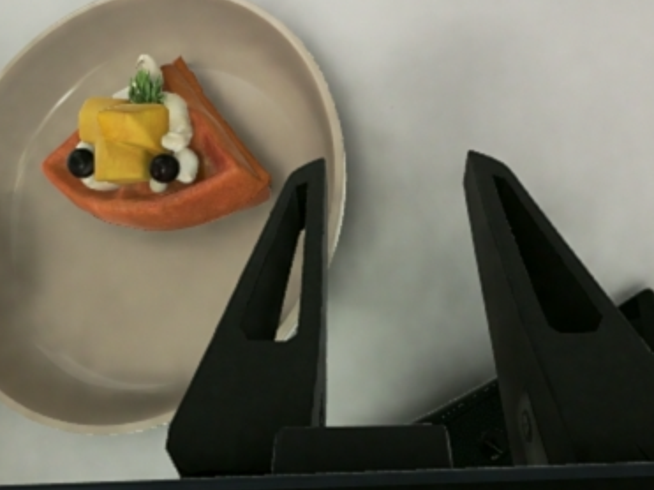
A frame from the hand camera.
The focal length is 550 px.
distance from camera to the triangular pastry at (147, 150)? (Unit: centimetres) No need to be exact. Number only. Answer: 23
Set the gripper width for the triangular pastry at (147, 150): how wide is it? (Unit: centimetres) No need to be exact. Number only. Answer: 7
